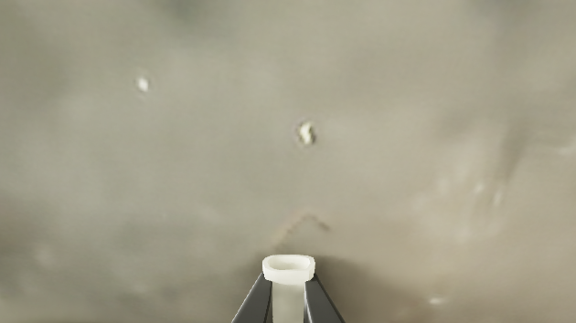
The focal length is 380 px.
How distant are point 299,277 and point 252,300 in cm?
1.5

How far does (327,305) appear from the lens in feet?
0.278

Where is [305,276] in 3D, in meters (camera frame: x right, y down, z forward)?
(0.005, 0.029, 0.097)

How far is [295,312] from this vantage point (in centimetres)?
10.3

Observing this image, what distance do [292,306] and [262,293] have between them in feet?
0.049

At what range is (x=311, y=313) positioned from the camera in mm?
81

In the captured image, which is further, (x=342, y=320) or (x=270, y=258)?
(x=270, y=258)

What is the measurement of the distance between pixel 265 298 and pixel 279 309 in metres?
0.017

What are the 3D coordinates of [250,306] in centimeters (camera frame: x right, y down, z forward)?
(-0.8, 3.2, 8.4)

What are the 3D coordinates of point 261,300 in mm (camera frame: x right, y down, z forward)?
(-6, 32, 87)

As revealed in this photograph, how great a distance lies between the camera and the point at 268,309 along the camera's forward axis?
8.3 centimetres

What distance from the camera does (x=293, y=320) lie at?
0.104 m

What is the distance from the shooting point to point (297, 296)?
0.328ft

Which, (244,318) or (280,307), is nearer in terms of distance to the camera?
(244,318)

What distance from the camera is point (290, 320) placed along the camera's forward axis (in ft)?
0.341

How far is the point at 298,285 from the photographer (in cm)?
9.8

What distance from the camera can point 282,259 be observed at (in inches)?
3.97
